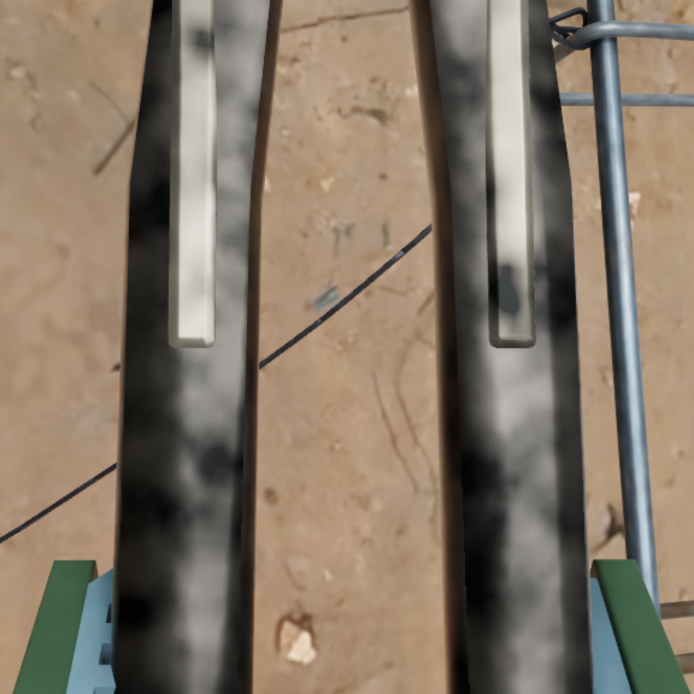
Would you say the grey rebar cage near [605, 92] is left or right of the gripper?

That's right.

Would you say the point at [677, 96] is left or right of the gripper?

That's right.

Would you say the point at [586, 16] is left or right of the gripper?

That's right.

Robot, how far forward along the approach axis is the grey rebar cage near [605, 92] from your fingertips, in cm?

That'd be 25.8 centimetres.

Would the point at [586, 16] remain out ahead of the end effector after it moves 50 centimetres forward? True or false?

False

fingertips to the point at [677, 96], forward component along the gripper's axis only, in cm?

That'd be 33.2 centimetres.

